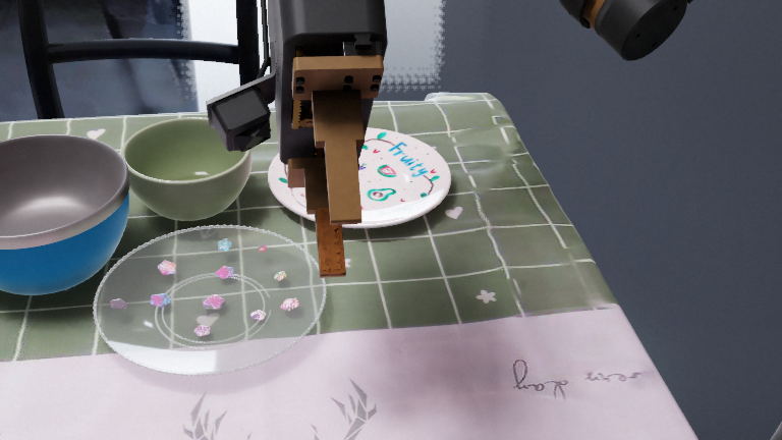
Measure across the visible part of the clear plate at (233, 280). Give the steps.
Physical size: about 14.5 cm
Edges: (94, 319), (325, 281)
Apparent size = sqrt((325 - 94)^2 + (319 - 281)^2) = 234 px
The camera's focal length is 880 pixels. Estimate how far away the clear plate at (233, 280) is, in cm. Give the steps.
Distance = focal length * physical size / apparent size = 880 * 14.5 / 234 = 54.5 cm
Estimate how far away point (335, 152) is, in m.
0.377
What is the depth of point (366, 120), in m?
0.449
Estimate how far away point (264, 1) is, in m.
0.430
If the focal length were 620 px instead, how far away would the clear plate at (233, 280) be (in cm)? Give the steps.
Distance = focal length * physical size / apparent size = 620 * 14.5 / 234 = 38.4 cm
